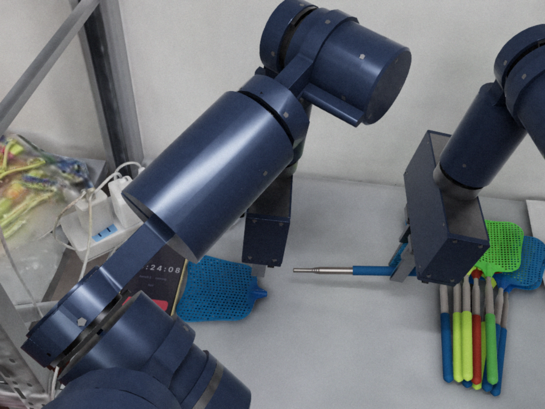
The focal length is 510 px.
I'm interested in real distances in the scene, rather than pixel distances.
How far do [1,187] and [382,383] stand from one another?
607mm

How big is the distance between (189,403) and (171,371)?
0.077ft

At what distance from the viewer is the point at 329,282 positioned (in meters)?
0.715

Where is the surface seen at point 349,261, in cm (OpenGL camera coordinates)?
(11.2, -8.2, -74.2)

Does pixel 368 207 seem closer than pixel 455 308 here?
No

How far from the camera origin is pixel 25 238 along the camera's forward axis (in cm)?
72.2

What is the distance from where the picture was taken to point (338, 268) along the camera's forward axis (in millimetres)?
664

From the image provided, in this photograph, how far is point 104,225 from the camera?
0.708 metres

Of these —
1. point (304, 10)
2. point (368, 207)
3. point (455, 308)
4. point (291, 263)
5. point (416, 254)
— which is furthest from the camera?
point (368, 207)

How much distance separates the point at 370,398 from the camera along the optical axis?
0.608m

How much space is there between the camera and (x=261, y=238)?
0.507 m

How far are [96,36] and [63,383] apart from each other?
1.673ft

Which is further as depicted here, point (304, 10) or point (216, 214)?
point (304, 10)

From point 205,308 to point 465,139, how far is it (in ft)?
1.262

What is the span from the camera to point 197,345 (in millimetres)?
640

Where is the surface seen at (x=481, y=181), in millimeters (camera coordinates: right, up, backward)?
(202, 22, -495)

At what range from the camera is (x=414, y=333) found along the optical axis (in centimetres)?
67.0
